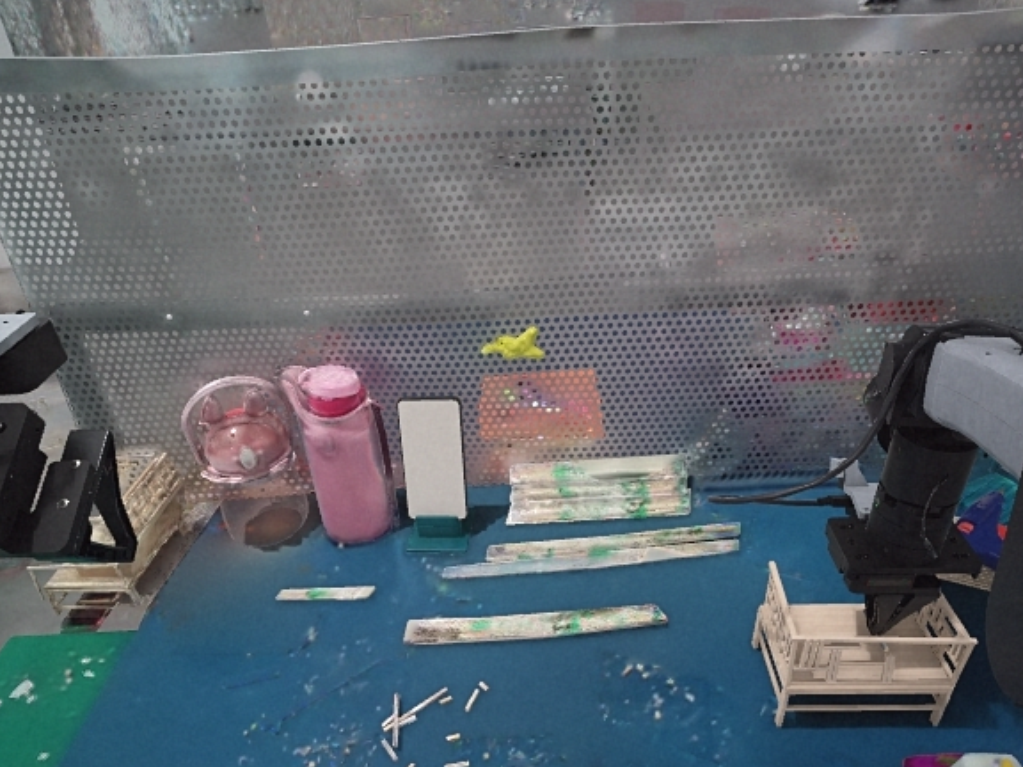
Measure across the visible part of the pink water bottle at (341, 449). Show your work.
True span ≈ 9.2 cm
Edges: (307, 461), (385, 434)
Span in the image = sqrt((385 - 307)^2 + (461 - 434)^2) = 83 px
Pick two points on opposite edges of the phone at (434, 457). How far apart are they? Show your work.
True span ≈ 7.4 cm
Edges: (401, 460), (465, 456)
Span in the image = sqrt((465 - 401)^2 + (460 - 456)^2) = 64 px
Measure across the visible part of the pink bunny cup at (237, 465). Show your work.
True span ≈ 10.5 cm
Edges: (206, 479), (294, 441)
Span in the image = sqrt((294 - 206)^2 + (479 - 441)^2) = 96 px
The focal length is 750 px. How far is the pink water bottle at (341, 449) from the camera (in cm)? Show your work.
Distance from the camera = focal length * true span / span in the image = 750 * 9.2 / 83 = 83.1 cm
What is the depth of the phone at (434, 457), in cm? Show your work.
Distance from the camera = focal length * true span / span in the image = 750 * 7.4 / 64 = 86.7 cm
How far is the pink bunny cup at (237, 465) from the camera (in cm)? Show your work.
Distance from the camera = focal length * true span / span in the image = 750 * 10.5 / 96 = 82.0 cm
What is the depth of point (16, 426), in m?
0.338
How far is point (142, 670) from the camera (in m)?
0.743
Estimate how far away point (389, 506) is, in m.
0.907
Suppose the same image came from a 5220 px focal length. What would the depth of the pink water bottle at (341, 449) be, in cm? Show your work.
Distance from the camera = focal length * true span / span in the image = 5220 * 9.2 / 83 = 578.6 cm
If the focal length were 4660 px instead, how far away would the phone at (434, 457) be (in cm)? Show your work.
Distance from the camera = focal length * true span / span in the image = 4660 * 7.4 / 64 = 538.8 cm
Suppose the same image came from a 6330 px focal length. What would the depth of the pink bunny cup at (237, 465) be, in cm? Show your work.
Distance from the camera = focal length * true span / span in the image = 6330 * 10.5 / 96 = 692.3 cm
